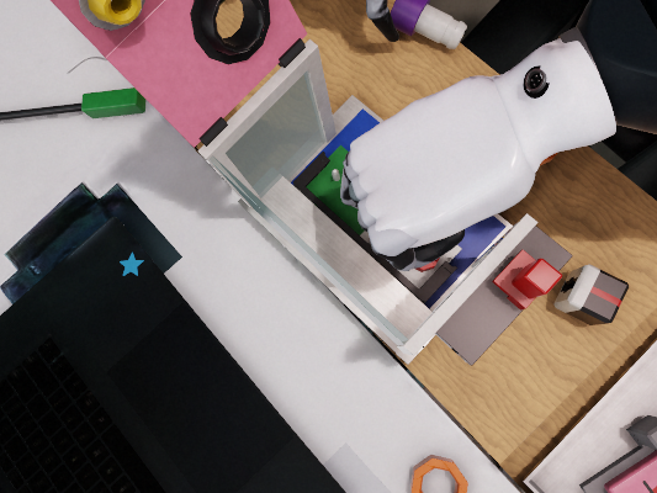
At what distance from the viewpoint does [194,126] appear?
0.302 meters

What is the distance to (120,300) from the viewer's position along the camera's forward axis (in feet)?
1.441

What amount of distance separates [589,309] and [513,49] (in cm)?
41.1

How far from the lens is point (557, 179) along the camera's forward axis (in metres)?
0.435

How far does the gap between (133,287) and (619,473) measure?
0.438 m

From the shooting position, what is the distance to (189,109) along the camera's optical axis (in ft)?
0.967

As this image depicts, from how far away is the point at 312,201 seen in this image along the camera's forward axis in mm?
428

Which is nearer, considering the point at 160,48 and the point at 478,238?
the point at 160,48

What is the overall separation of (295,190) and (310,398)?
18.0 cm

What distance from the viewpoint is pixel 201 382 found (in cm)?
41.7

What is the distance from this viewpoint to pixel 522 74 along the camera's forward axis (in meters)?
0.247

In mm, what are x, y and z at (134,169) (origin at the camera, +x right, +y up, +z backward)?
(-191, 76, -480)

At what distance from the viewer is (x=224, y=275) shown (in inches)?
17.68

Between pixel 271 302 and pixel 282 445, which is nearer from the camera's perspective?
pixel 282 445

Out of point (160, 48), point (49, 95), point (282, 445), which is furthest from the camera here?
point (49, 95)

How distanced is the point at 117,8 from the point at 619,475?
18.83 inches

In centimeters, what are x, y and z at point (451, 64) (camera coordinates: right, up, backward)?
(11.6, 17.2, -46.7)
